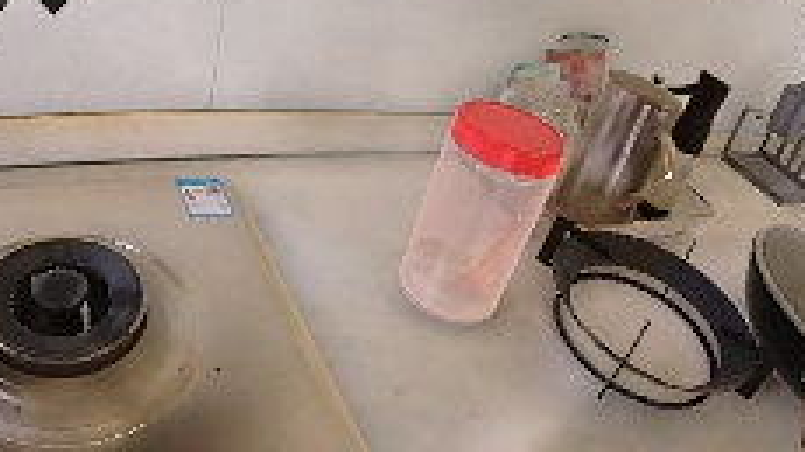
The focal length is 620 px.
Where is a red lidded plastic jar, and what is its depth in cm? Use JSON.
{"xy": [456, 285], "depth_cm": 52.6}
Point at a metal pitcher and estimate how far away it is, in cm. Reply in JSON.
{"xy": [589, 173], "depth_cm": 72.9}
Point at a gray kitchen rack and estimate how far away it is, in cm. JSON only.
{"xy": [792, 99], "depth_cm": 99.8}
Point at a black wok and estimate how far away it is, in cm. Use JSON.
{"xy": [764, 317], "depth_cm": 55.3}
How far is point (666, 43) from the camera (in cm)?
92.3
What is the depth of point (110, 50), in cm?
57.0
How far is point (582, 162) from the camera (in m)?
0.737
